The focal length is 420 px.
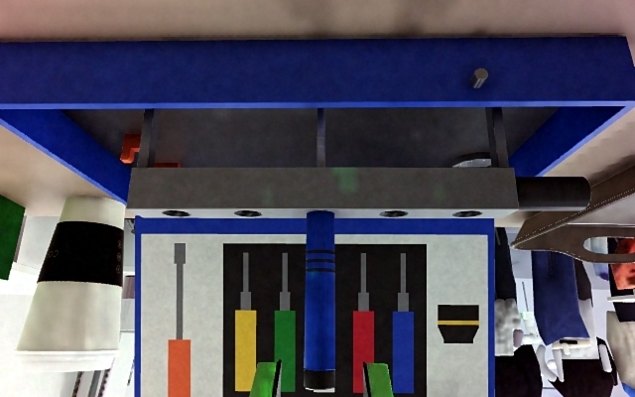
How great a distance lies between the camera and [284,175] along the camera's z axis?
192 millimetres

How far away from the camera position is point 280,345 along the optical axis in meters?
0.362

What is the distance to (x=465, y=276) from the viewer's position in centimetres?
35.9

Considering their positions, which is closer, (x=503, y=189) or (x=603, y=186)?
(x=503, y=189)

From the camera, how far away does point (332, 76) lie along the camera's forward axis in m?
0.197

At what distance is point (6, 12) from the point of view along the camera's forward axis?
0.190 m

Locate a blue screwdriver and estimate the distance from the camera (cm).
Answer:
(323,380), 16.9 cm

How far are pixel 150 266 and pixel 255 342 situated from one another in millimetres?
113

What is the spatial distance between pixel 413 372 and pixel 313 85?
0.273 metres

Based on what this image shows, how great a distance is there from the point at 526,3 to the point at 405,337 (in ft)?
0.890

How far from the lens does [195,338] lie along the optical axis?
36.4 cm

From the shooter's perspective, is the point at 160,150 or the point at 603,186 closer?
the point at 160,150

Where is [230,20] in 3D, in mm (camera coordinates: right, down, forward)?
(-40, -83, 194)

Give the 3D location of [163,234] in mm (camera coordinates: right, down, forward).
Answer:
(-135, 32, 366)

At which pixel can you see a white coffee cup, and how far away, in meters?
(72, 291), 0.401 meters

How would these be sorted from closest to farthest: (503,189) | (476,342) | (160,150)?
(503,189) < (160,150) < (476,342)

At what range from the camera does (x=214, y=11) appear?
189 millimetres

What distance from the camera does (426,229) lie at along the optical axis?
0.360 metres

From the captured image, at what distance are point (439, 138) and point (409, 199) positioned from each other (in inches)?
4.65
